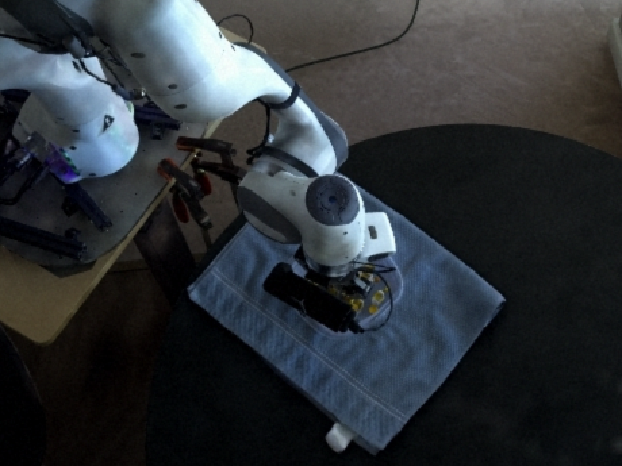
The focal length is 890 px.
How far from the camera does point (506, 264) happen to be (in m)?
1.490

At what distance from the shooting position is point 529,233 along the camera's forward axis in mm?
1512

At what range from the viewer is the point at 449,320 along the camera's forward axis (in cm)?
144.5

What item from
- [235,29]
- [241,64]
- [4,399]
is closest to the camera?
[241,64]

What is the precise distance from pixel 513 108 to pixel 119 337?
4.035ft

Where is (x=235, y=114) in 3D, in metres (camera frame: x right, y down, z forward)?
(-0.210, -0.335, 2.521)

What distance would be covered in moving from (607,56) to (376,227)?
5.146ft

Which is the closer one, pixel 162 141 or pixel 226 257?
pixel 226 257

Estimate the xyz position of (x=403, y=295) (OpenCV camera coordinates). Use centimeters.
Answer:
(15.3, 10.3, 146.9)

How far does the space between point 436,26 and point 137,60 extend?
1789mm

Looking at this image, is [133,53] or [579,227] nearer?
[133,53]

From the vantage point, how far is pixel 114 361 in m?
2.233

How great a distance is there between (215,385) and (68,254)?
340mm

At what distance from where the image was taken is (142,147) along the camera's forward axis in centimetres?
162.3

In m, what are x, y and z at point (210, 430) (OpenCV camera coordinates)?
(-0.155, 0.305, 1.398)

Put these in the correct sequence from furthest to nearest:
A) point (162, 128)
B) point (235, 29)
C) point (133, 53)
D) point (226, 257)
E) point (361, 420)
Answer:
point (235, 29) > point (162, 128) > point (226, 257) > point (361, 420) > point (133, 53)

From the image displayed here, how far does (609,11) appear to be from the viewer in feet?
8.565

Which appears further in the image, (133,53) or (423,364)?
(423,364)

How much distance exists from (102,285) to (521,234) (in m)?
1.212

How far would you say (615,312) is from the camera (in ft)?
4.744

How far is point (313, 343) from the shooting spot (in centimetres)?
143.9

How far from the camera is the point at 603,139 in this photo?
2426 mm

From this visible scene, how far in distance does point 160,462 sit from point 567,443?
0.624 meters
